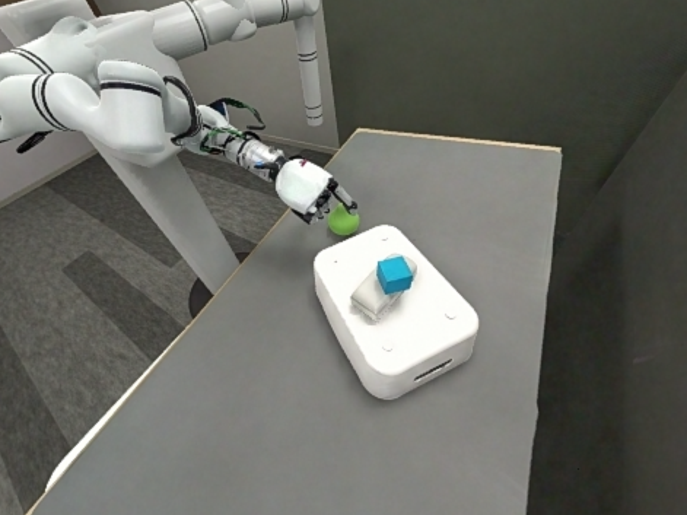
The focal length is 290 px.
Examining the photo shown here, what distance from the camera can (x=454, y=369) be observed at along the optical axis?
1.658 ft

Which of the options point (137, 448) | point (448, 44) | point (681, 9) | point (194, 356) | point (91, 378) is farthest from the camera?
point (91, 378)

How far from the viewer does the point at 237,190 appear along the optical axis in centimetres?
218.9

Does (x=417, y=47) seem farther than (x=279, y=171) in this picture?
Yes

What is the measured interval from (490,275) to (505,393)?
8.58 inches

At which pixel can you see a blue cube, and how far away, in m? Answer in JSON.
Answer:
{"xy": [396, 280], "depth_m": 0.428}

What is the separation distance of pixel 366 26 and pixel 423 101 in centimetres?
36.4

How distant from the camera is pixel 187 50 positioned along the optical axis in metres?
0.584

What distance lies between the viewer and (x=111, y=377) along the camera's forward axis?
133.0 centimetres

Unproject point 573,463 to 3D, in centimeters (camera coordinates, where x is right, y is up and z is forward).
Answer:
(46.0, -41.6, 69.0)

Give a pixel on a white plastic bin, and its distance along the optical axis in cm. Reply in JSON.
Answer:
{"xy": [429, 310], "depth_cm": 47.1}

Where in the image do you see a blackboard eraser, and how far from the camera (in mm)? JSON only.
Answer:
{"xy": [375, 310], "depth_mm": 443}

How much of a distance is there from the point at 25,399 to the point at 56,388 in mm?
152

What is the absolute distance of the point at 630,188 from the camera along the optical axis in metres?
0.898

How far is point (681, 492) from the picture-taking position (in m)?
0.430

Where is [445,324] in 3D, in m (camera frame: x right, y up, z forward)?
(0.141, -0.094, 0.455)

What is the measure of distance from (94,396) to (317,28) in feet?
7.685

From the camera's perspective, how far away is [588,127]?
1050mm

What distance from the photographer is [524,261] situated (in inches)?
24.54

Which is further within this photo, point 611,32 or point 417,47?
point 417,47
